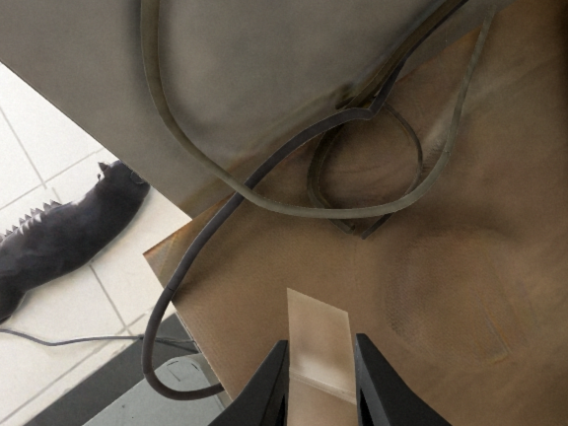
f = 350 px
1. Is the separation between the dark grey cord at (156, 321) and the camera under 0.3 metres? (Y/N)
Y
2. distance point (217, 287) and the olive-brown cable at (393, 61)
Measure in meters.
0.134 metres
3. how far apart the dark grey cord at (156, 321) and the black cat at (66, 228)
Measure in meters.
0.845 metres
4. From point (378, 257), how far is point (228, 210), in meters?
0.067 metres
5. Say how far point (207, 258) is from point (499, 227). Measure in meters.
0.131 metres
6. Between point (120, 177) and point (219, 355), which is nearer the lens?
Point (219, 355)
7. From this vantage point, how far off is the black cat at (66, 228), in meters?
0.868 metres
8. Depth of the olive-brown cable at (393, 61) from the viewer, in meters?
0.163 metres
